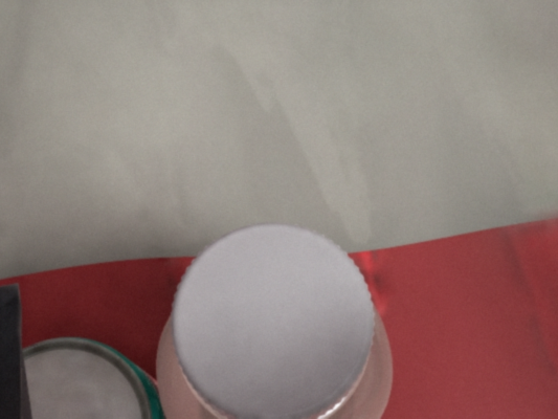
- What distance is there between the surface at 111,29 and the surface at 460,232? (in centimeters) Reply in plain English.
- 20.4 cm
- I need the actual distance from the surface at 51,292 to the surface at 358,68, not the on-screen one. (in centimeters) Reply in plain English.
- ~18.6 cm
- Tell me the distance from the viewpoint to the surface at 51,292. (in centimeters) Reply in plain English.
- Estimated at 36.1 cm.
- Give me the direct distance from the surface at 61,217 to the surface at 225,359. (in centimeters) Reply in plain English.
- They're about 24.3 cm apart.
- Seen from the camera, which is farther off, the surface at 460,232 or the surface at 225,359? Reply in plain English.
- The surface at 460,232 lies farther out.
